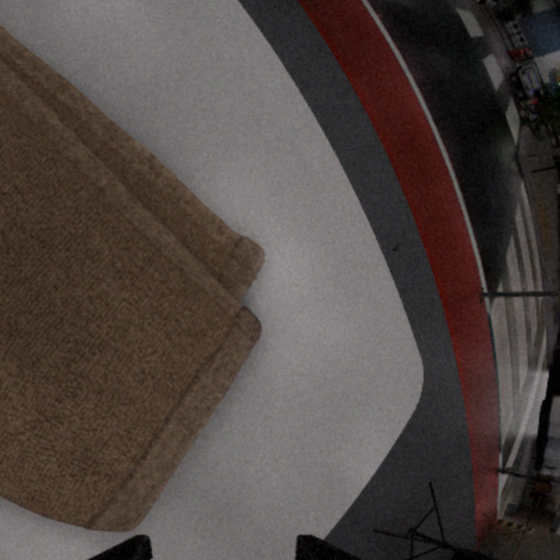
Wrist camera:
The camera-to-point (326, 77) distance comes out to 1.523 metres.
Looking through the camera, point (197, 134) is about 0.180 metres away.
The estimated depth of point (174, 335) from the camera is 0.156 metres.
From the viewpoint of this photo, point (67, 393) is 0.122 metres away.
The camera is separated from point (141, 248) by 0.150 metres.
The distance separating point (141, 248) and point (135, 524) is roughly 0.124 metres.
